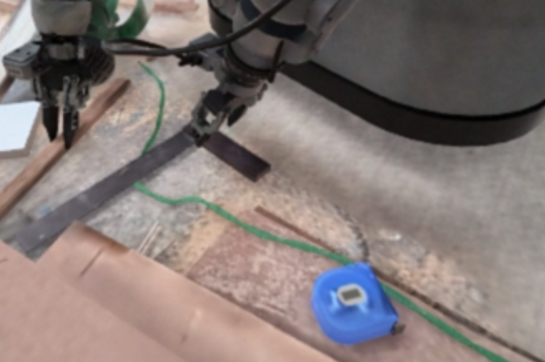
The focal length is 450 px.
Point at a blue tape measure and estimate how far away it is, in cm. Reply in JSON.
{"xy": [344, 304], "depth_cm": 40.4}
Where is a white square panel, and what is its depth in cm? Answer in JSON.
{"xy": [2, 138], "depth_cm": 67.3}
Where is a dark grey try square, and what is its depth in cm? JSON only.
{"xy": [163, 155], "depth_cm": 64.5}
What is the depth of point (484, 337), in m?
0.41
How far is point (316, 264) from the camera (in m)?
0.47
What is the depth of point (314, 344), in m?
0.41
